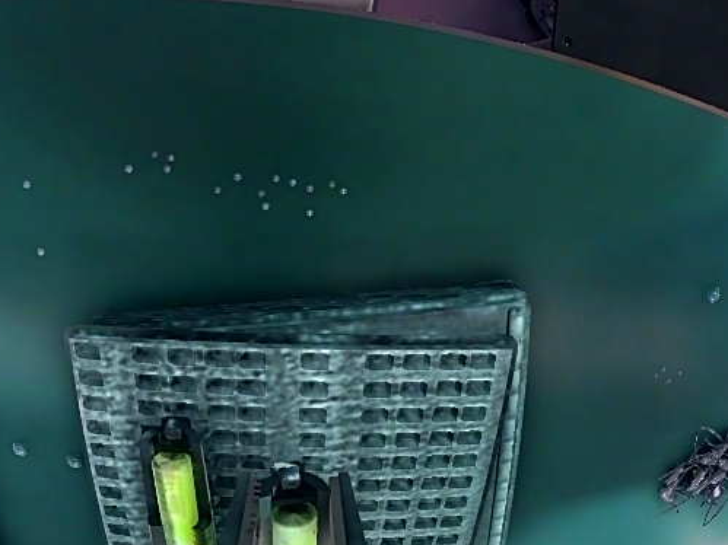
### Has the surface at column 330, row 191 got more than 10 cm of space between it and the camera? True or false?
true

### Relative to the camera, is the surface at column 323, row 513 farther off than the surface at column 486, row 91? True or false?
false

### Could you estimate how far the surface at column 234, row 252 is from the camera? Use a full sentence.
Looking through the camera, the surface at column 234, row 252 is about 19.9 cm away.

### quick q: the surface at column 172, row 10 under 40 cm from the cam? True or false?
true

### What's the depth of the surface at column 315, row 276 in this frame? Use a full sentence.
Measured from the camera, the surface at column 315, row 276 is 20.5 cm away.

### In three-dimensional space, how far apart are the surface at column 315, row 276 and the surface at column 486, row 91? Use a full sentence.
The 3D distance between the surface at column 315, row 276 and the surface at column 486, row 91 comes to 9.5 cm.

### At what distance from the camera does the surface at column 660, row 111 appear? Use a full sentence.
Seen from the camera, the surface at column 660, row 111 lies at a depth of 20.1 cm.

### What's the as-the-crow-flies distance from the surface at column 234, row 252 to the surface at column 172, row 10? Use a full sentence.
The Euclidean distance from the surface at column 234, row 252 to the surface at column 172, row 10 measures 9.4 cm.

